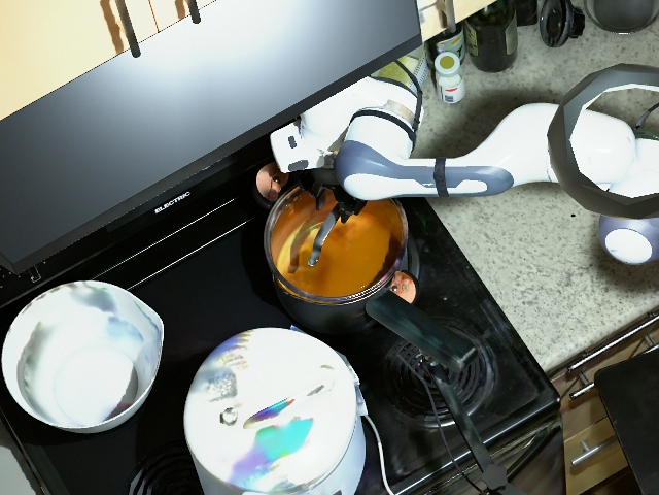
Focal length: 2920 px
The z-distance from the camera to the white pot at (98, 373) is 465 cm.
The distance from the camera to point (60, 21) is 369 cm.
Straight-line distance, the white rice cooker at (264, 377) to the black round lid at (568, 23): 88 cm.
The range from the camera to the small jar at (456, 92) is 481 cm.
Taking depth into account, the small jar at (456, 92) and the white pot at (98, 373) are 75 cm apart.
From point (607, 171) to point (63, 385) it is 103 cm.
